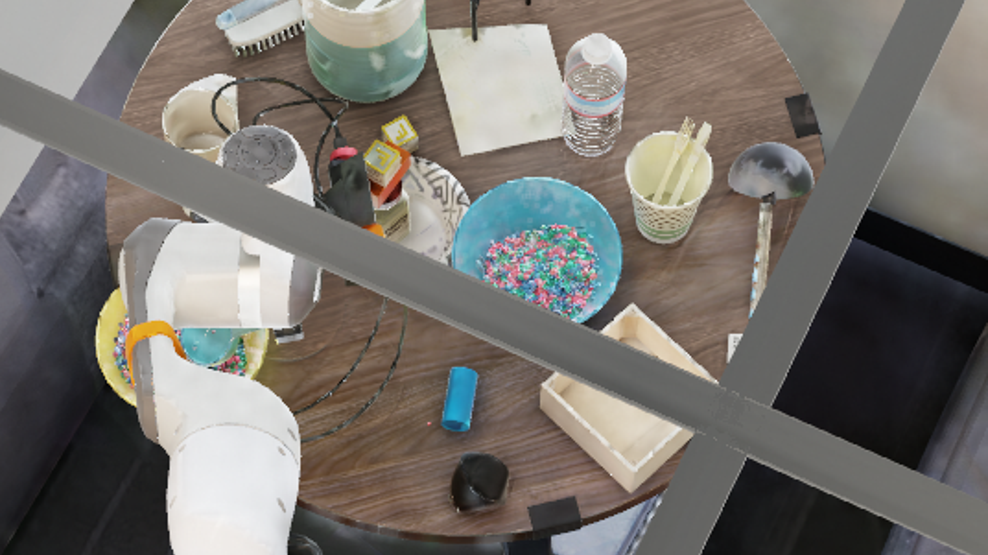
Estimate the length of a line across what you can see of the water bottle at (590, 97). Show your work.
Physical size: about 6.3 cm
Endpoints: (562, 96), (622, 100)
Size in pixels = sqrt((622 - 562)^2 + (100 - 96)^2) = 60 px
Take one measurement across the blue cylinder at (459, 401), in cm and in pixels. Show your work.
Physical size: about 6.7 cm
Endpoints: (454, 431), (465, 367)
Size in pixels = sqrt((465 - 454)^2 + (431 - 367)^2) = 65 px
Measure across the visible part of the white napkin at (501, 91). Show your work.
Physical size: about 13.2 cm
Endpoints: (489, 27), (512, 145)
Size in pixels = sqrt((512 - 489)^2 + (145 - 27)^2) = 120 px
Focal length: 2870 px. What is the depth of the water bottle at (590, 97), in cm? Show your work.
Distance from the camera = focal length * physical size / size in pixels = 2870 * 6.3 / 60 = 301.4 cm
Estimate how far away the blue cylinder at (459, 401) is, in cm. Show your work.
Distance from the camera = focal length * physical size / size in pixels = 2870 * 6.7 / 65 = 295.8 cm
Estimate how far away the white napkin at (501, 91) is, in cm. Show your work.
Distance from the camera = focal length * physical size / size in pixels = 2870 * 13.2 / 120 = 315.7 cm
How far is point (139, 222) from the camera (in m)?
3.053
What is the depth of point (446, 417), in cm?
292.8
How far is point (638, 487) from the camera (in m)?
2.922
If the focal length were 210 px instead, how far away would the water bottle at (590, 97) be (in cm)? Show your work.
Distance from the camera = focal length * physical size / size in pixels = 210 * 6.3 / 60 = 22.1 cm
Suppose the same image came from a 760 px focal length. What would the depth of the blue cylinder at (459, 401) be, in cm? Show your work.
Distance from the camera = focal length * physical size / size in pixels = 760 * 6.7 / 65 = 78.3 cm
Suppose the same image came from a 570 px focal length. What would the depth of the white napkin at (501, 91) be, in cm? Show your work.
Distance from the camera = focal length * physical size / size in pixels = 570 * 13.2 / 120 = 62.7 cm
